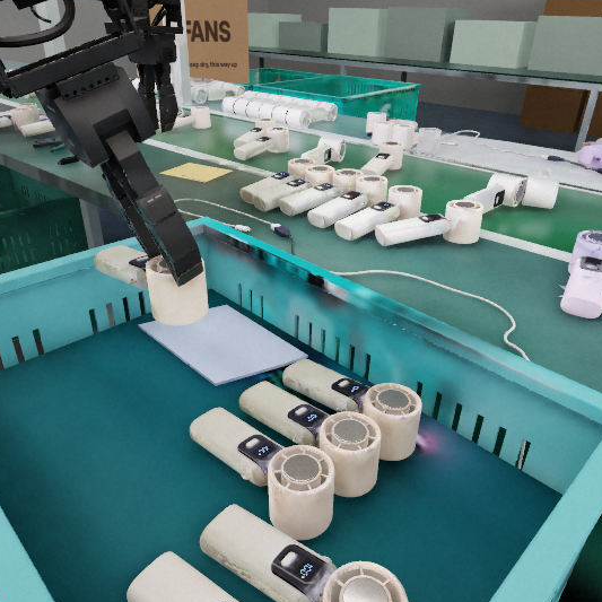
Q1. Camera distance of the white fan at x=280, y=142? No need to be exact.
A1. 131 cm.

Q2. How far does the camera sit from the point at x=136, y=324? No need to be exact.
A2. 72 cm.

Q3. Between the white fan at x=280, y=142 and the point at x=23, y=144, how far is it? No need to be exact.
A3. 65 cm.

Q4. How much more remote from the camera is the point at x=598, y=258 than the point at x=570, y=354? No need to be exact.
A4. 13 cm.

